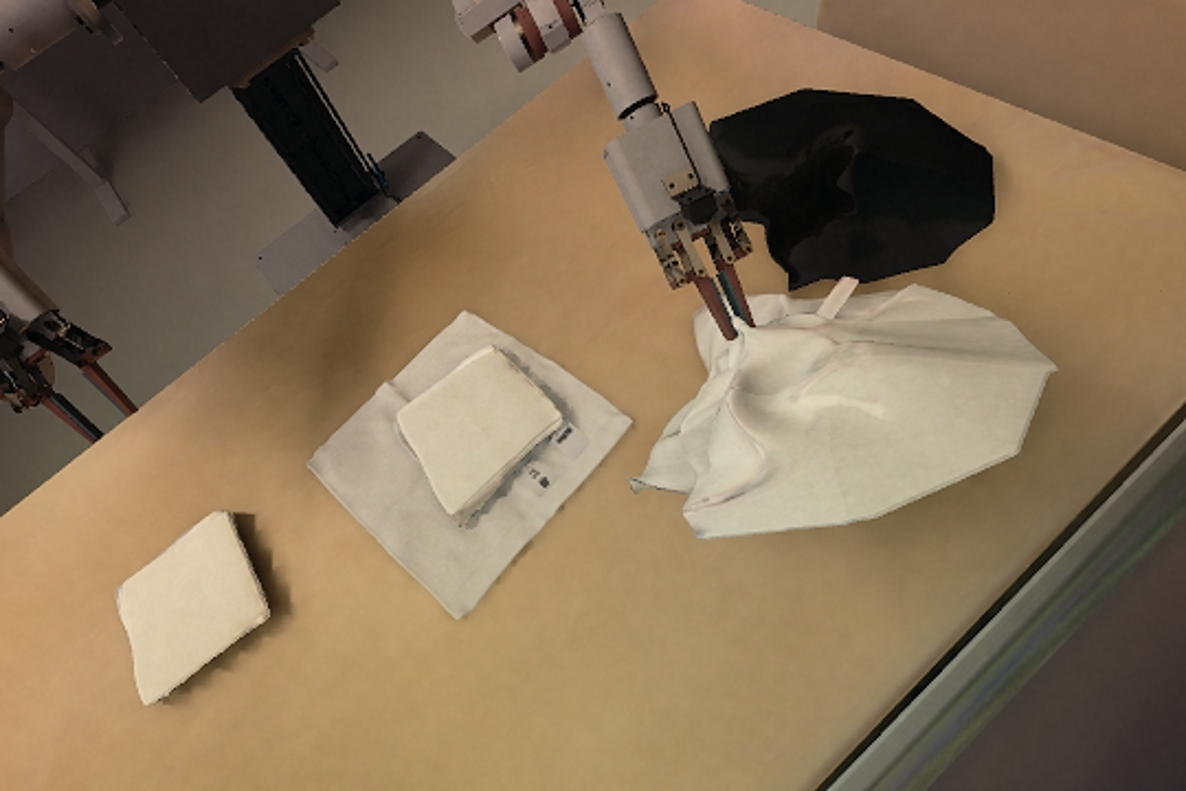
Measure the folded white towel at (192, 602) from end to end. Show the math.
Actual size ≈ 16.2 cm
Edge pixels: (131, 648), (249, 560)
Size in the image = sqrt((249 - 131)^2 + (648 - 560)^2) = 147 px
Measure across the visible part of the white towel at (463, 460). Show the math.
Actual size ≈ 30.4 cm
Edge pixels: (380, 544), (560, 364)
Size in the image = sqrt((560 - 380)^2 + (544 - 364)^2) = 255 px
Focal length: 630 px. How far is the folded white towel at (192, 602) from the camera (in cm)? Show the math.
Distance from the camera = focal length * actual size / size in the image = 630 * 16.2 / 147 = 69.4 cm
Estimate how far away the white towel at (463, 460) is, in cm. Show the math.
Distance from the camera = focal length * actual size / size in the image = 630 * 30.4 / 255 = 75.1 cm
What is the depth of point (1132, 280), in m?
0.654
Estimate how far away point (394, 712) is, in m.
0.644
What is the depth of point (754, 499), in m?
0.444
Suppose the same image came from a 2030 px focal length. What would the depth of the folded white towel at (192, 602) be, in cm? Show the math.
Distance from the camera = focal length * actual size / size in the image = 2030 * 16.2 / 147 = 223.7 cm
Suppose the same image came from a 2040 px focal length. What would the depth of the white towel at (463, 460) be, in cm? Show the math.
Distance from the camera = focal length * actual size / size in the image = 2040 * 30.4 / 255 = 243.2 cm
